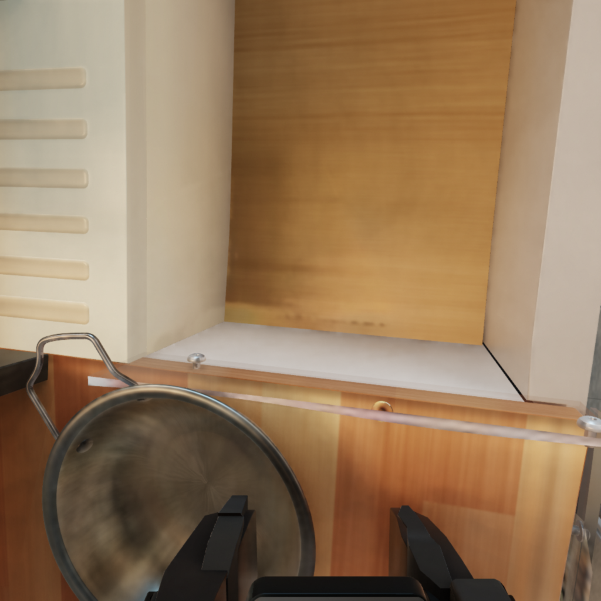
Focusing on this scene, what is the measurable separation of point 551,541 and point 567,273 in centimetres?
8.7

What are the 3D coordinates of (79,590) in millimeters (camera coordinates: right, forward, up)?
(-77, 156, -101)

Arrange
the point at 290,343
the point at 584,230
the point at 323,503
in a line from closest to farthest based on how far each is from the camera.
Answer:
the point at 584,230 < the point at 323,503 < the point at 290,343

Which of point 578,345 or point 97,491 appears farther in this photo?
point 97,491

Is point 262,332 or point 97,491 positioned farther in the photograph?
point 262,332

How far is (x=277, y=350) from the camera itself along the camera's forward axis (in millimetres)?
208

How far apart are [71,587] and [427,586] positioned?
0.127m

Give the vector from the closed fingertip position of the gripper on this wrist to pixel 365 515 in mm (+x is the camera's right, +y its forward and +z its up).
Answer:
(16, 23, -5)

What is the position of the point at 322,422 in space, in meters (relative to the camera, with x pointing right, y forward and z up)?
(0.008, 0.159, -0.043)

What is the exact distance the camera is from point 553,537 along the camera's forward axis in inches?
5.74

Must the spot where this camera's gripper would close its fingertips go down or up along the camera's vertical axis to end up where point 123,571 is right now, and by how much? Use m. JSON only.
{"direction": "down", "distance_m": 0.030}

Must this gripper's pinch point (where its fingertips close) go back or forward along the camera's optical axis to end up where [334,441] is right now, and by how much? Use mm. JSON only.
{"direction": "forward", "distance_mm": 22}

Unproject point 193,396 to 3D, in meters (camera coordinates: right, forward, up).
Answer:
(-0.032, 0.136, -0.029)

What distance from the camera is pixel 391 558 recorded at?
5.28 inches

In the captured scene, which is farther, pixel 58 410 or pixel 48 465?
pixel 58 410

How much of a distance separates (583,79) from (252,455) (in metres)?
0.166

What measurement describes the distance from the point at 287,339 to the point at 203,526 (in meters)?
0.116

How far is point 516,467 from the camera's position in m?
0.146

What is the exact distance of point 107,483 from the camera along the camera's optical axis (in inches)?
6.79

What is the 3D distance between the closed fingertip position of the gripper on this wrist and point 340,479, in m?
0.025

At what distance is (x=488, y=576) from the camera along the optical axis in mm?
152

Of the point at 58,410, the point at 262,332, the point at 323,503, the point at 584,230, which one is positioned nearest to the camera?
the point at 584,230

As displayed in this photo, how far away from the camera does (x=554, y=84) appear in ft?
0.481

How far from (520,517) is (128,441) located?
141 mm

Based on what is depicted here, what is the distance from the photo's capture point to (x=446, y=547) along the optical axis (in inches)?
4.54

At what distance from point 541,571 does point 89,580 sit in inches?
6.11

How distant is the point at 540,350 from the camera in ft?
0.492
